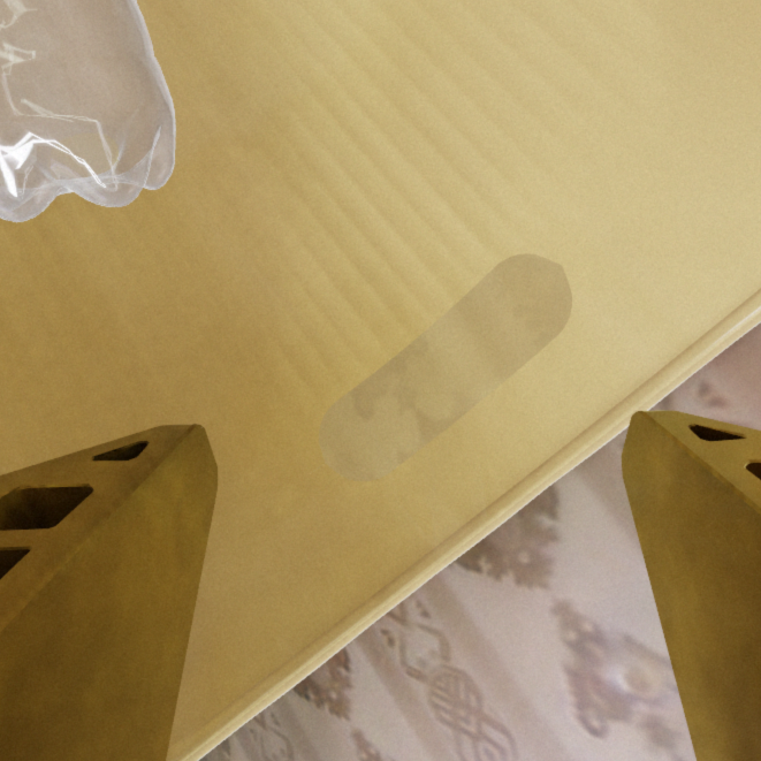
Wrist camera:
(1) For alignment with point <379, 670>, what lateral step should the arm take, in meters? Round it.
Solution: 0.02 m to the left, more or less.
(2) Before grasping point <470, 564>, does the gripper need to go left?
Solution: No
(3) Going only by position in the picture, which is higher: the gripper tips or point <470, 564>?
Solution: In the picture, the gripper tips appear higher than point <470, 564>.
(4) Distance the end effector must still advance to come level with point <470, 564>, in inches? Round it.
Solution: Around 2 in to go.
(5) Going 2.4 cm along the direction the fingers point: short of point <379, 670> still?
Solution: Yes
